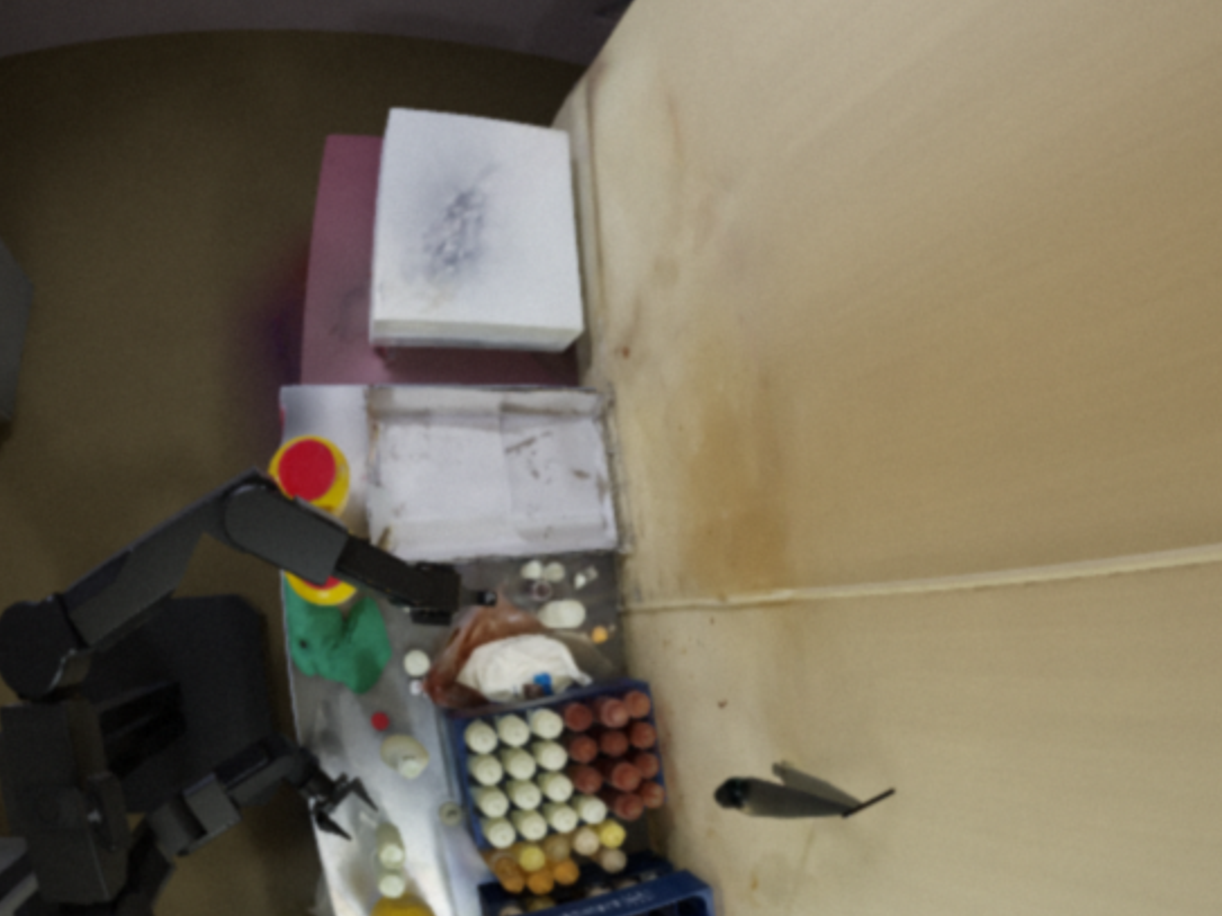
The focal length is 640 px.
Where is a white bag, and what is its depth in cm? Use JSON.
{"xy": [541, 674], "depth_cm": 132.9}
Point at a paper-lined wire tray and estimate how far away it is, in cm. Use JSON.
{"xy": [489, 489], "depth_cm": 139.0}
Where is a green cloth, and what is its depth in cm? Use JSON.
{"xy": [352, 651], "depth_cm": 119.4}
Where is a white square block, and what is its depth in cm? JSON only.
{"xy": [473, 273], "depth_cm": 139.2}
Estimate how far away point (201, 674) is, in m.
1.431
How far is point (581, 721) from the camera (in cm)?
125.8
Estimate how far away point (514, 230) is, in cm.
145.8
